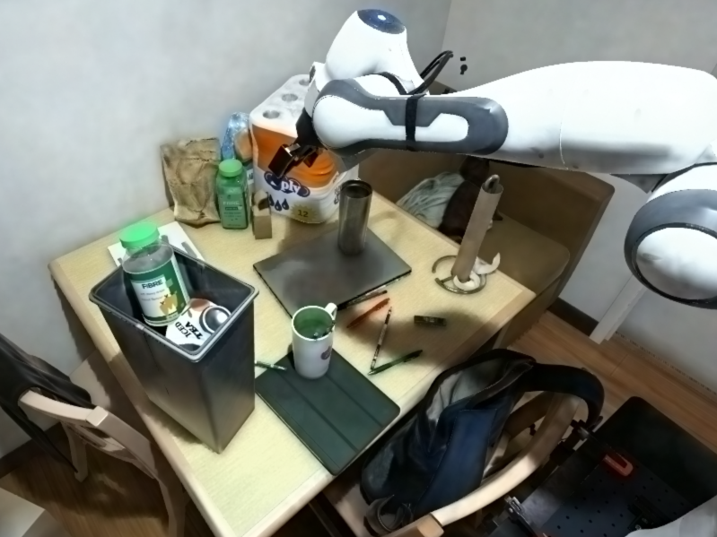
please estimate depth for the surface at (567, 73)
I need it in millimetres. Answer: Around 499 mm
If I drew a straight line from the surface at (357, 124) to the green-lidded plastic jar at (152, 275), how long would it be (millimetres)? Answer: Around 385 mm
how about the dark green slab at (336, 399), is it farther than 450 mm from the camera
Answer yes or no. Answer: Yes
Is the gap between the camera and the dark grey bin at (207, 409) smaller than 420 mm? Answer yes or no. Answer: No
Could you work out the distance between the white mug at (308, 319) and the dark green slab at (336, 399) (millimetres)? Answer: Around 171 mm
